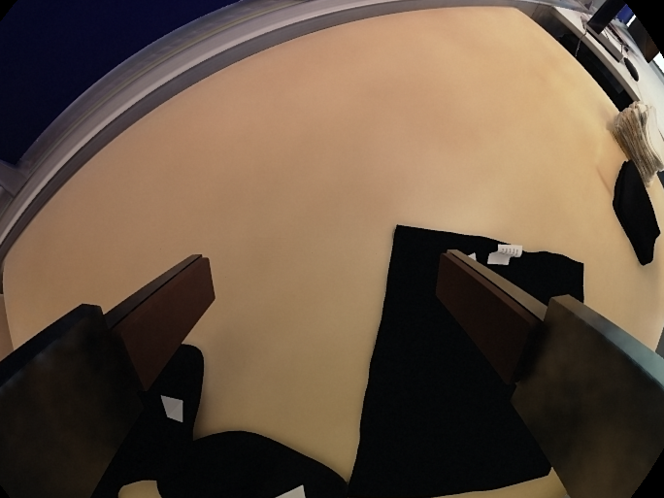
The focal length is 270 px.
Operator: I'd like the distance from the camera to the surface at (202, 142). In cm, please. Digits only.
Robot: 30.1
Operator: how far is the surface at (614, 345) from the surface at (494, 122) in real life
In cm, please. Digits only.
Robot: 41.9
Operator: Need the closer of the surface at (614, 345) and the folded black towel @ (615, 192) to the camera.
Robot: surface at (614, 345)
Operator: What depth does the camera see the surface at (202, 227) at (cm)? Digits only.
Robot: 27.5
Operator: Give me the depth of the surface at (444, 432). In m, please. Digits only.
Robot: 0.225
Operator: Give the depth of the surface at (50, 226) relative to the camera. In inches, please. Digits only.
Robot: 10.5
